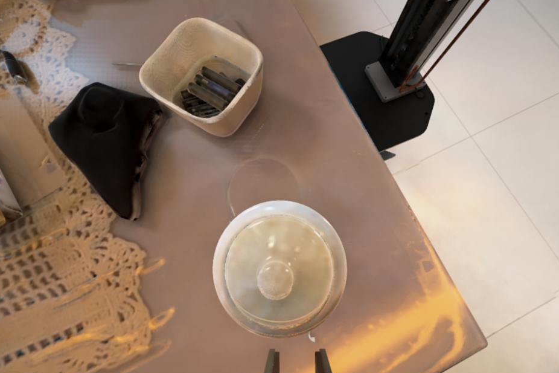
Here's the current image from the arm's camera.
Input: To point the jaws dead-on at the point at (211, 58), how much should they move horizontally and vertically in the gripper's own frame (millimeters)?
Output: Left: 88mm, up: 259mm
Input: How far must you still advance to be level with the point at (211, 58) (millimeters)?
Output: 64mm
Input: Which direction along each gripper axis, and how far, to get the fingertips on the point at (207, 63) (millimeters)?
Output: Left: 93mm, up: 257mm, forward: 67mm
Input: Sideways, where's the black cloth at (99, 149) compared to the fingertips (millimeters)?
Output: Left: 175mm
